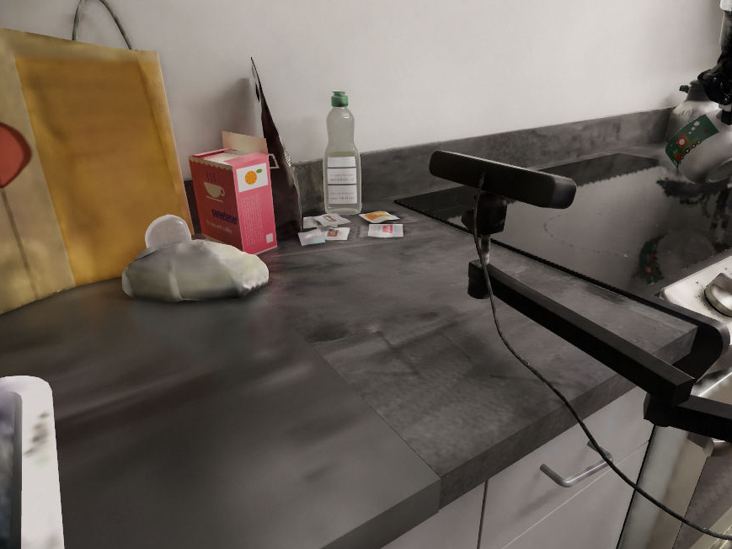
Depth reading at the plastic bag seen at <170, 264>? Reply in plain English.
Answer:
Seen from the camera, the plastic bag seen at <170, 264> lies at a depth of 60.2 centimetres.
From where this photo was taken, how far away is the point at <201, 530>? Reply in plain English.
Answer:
From the viewpoint of this photo, the point at <201, 530> is 32.9 centimetres away.
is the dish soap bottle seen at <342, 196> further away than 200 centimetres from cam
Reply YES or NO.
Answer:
NO
